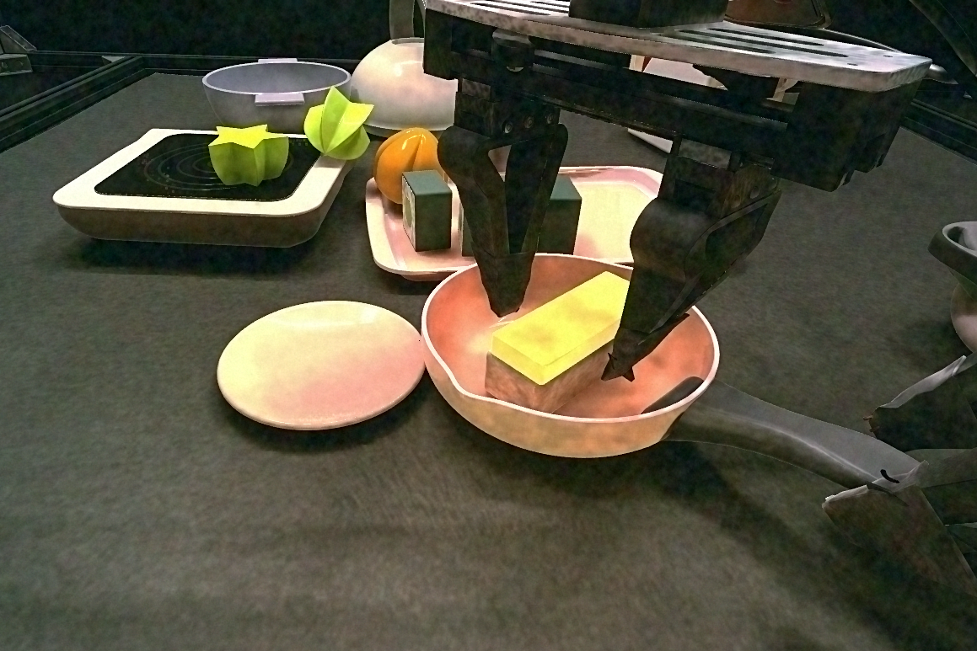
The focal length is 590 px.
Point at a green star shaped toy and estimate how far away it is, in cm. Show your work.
Location: (257, 164)
Edges: (210, 157), (288, 154)
Span in pixels = sqrt((288 - 210)^2 + (157 - 154)^2) = 78 px
Actual span ≈ 4.2 cm
Distance from the camera = focal length * actual span / span in pixels = 590 * 4.2 / 78 = 31.8 cm
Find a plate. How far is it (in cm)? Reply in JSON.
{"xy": [344, 383], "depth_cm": 24.6}
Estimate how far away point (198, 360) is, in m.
0.264
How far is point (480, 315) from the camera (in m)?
0.284
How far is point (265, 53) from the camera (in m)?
0.719
